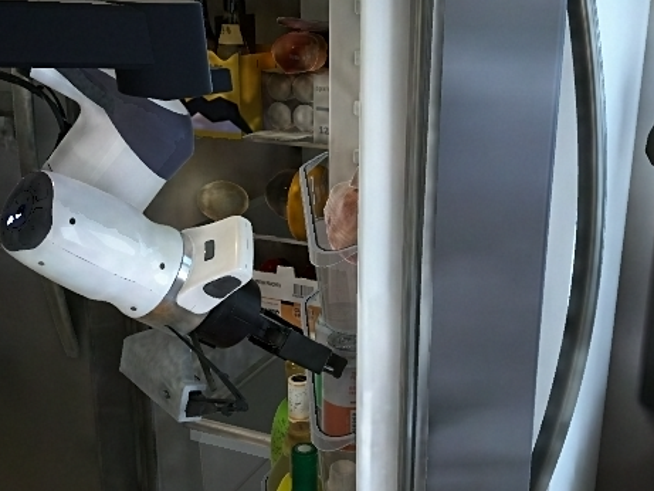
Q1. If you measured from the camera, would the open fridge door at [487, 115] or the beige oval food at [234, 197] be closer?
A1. open fridge door

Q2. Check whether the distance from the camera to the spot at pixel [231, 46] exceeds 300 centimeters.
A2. No.

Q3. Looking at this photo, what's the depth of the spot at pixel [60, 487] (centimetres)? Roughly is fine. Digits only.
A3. 157

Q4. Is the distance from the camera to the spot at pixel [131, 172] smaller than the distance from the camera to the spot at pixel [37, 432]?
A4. Yes.

